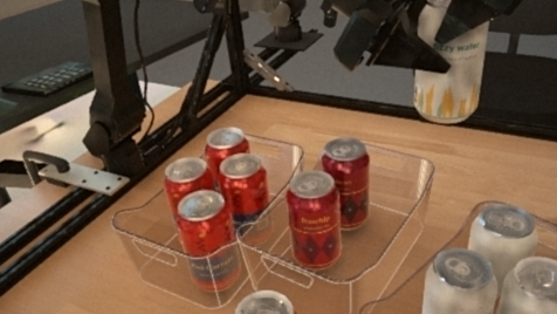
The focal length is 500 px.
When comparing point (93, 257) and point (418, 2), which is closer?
point (418, 2)

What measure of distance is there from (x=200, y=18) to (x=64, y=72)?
0.48 m

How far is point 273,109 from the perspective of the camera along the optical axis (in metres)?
1.06

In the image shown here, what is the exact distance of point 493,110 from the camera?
152.2 cm

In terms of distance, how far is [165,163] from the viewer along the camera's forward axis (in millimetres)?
920

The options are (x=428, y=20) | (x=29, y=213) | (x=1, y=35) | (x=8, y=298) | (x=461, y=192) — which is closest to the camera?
(x=428, y=20)

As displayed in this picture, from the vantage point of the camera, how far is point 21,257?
2.325ft

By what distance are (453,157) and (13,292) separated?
70.0 cm

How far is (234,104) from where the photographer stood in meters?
1.09

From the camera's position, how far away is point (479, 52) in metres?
0.48

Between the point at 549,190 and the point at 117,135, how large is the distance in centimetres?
66.9

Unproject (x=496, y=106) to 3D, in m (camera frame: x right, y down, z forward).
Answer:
(0.669, -0.156, 1.527)

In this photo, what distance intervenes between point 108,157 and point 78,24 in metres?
0.96

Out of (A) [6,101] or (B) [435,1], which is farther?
(A) [6,101]

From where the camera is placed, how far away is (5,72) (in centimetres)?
131.6

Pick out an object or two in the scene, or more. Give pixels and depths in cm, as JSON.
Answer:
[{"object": "dark red soda can", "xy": [310, 191], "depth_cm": 60.0}, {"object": "white soda can", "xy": [460, 284], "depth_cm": 45.9}]

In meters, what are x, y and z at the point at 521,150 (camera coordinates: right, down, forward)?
(0.412, -0.011, 0.845)

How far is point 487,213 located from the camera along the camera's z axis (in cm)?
53.7
